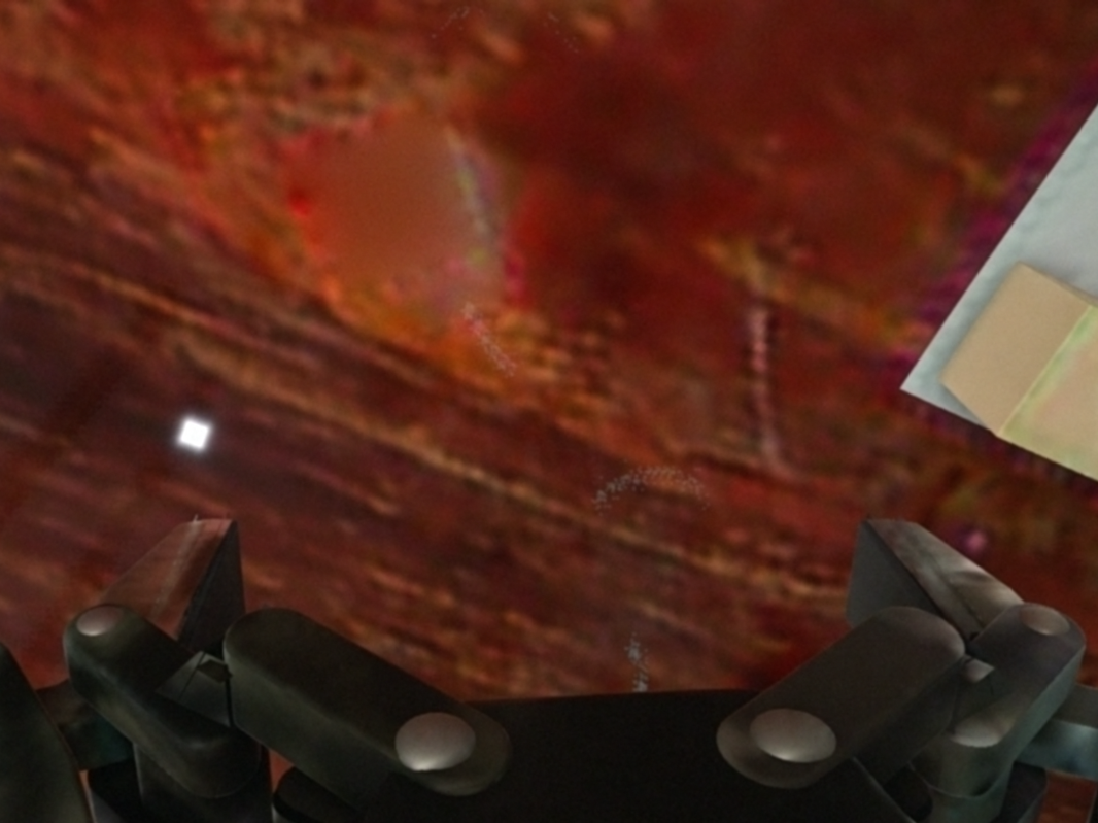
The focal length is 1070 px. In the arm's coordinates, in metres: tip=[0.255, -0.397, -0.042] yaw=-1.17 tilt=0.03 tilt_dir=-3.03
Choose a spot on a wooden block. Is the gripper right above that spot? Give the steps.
Wooden block: at (1059, 373)
Where the gripper would land: (525, 398)
Offset right in the image ≈ 0.100 m
Offset up in the image ≈ 0.017 m
Image right, in the arm's axes = (cos(yaw), sin(yaw)) = (cos(-1.17), sin(-1.17)) = (0.390, -0.921)
Image up, in the arm's axes = (-sin(yaw), cos(yaw)) = (0.921, 0.390)
Move = offset right × image right + offset up × image up = 0.100 × (0.390, -0.921) + 0.017 × (0.921, 0.390) = (0.055, -0.085) m
Target = tip + move = (0.255, -0.397) + (0.055, -0.085) = (0.310, -0.482) m
Length of the move = √(0.055² + (-0.085)²) = 0.101 m
Lined up (within 0.02 m)? 0.101 ≥ 0.02, so no
